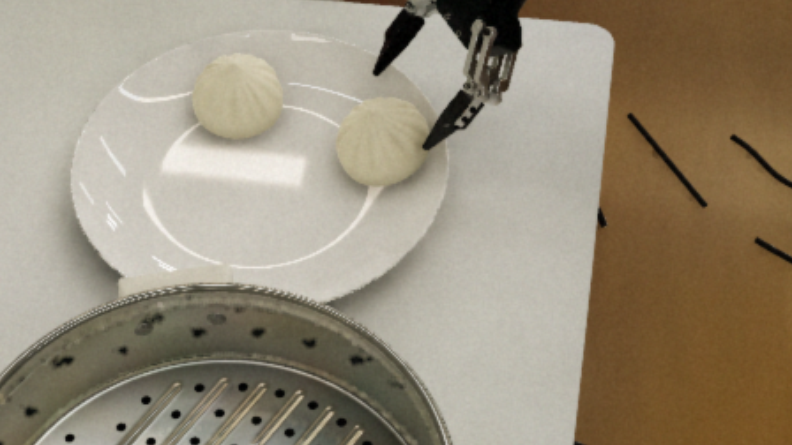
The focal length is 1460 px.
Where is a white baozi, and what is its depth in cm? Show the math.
Pixel: (257, 92)
Edges: (192, 96), (282, 96)
Size in pixels = 282 - 192 = 90 px
Actual size: about 7.7 cm
Depth = focal length * actual size / size in pixels = 1460 * 7.7 / 90 = 124.9 cm
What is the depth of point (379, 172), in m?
1.191
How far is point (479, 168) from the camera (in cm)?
123.1
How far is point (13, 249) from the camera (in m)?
1.213
